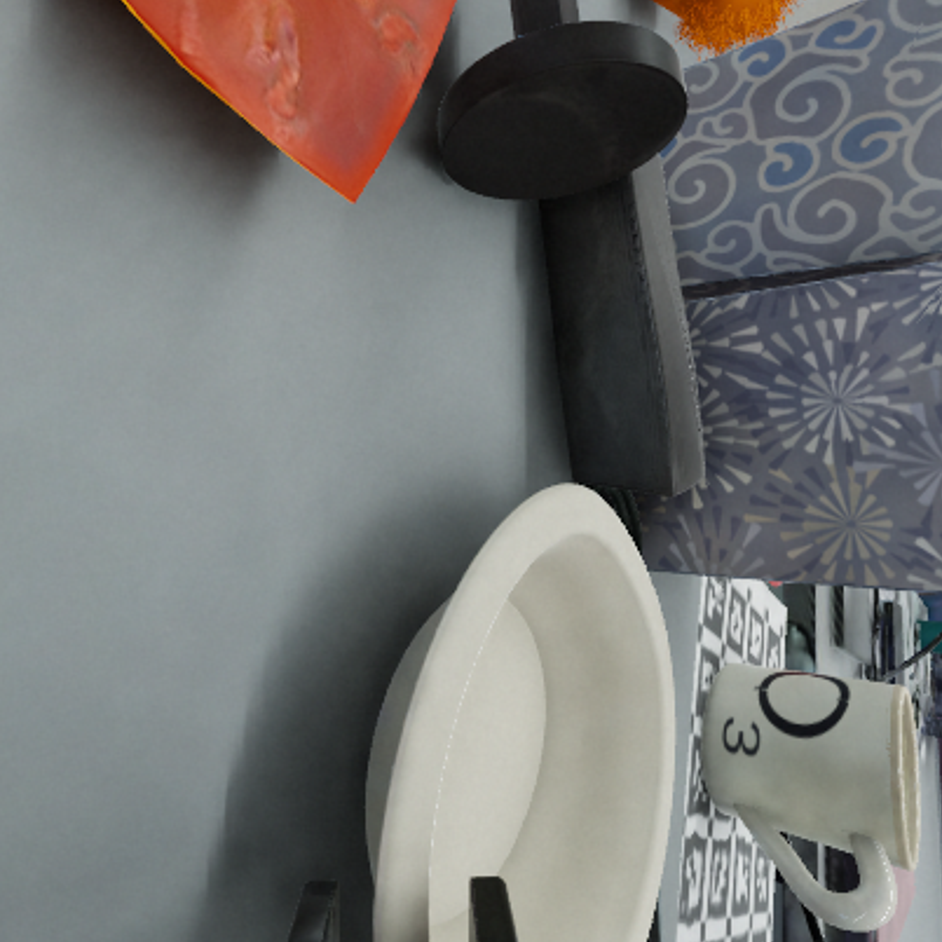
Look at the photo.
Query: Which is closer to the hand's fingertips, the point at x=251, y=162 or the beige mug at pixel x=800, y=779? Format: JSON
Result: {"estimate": "point at x=251, y=162"}
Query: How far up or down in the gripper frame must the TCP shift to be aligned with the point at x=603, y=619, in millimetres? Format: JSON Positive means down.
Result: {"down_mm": -40}
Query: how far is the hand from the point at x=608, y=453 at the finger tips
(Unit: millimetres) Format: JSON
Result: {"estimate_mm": 158}
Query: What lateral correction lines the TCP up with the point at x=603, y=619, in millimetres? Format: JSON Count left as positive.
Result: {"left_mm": -63}
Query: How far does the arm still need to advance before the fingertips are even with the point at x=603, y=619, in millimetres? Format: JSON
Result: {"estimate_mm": 96}
